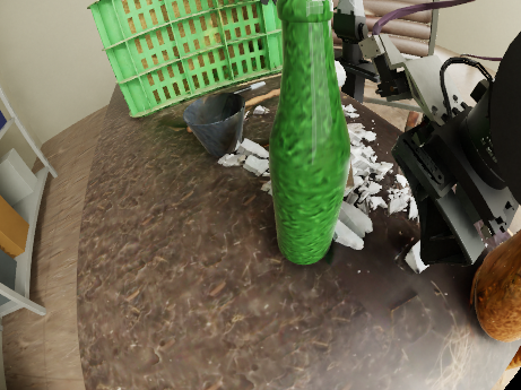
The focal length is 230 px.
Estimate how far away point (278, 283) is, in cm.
21.3
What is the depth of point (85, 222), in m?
0.314
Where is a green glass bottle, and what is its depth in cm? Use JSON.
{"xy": [309, 230], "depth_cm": 16.8}
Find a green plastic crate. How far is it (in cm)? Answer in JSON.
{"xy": [141, 101], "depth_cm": 50.0}
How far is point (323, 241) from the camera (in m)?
0.186
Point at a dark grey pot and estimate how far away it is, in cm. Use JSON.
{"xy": [211, 115], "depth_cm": 38.5}
